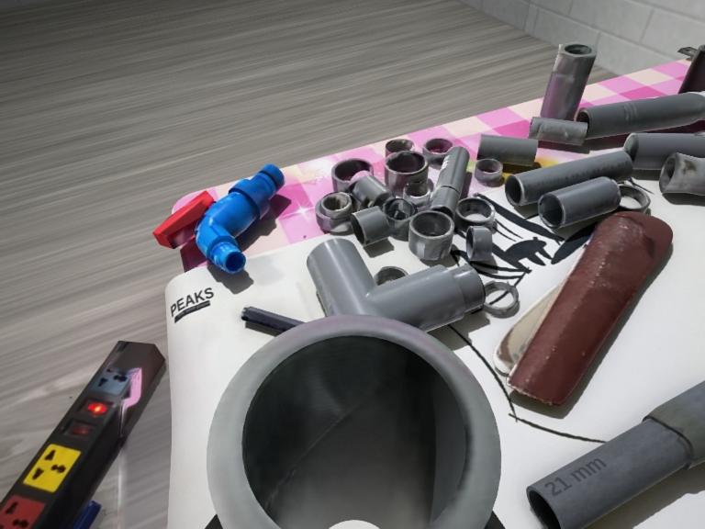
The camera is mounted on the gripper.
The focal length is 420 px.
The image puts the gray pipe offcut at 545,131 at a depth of 36.4 centimeters.
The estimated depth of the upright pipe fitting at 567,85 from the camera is 37.1 centimeters.
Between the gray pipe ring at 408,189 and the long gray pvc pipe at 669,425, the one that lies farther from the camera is the gray pipe ring.
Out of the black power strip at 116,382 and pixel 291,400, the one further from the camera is the black power strip at 116,382.
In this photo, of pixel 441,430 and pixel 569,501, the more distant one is pixel 569,501.
